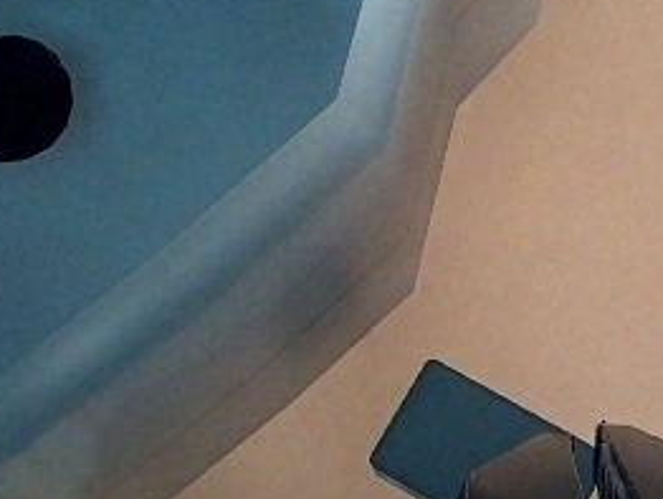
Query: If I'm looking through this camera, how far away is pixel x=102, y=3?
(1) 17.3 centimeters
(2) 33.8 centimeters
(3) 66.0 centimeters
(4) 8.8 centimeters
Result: 4
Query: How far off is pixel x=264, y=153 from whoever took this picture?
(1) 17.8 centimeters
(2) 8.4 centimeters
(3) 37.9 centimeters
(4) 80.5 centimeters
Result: 2
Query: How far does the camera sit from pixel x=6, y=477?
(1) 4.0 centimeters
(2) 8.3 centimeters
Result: 2
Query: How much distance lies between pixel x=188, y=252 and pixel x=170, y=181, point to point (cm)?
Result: 0.5 centimeters
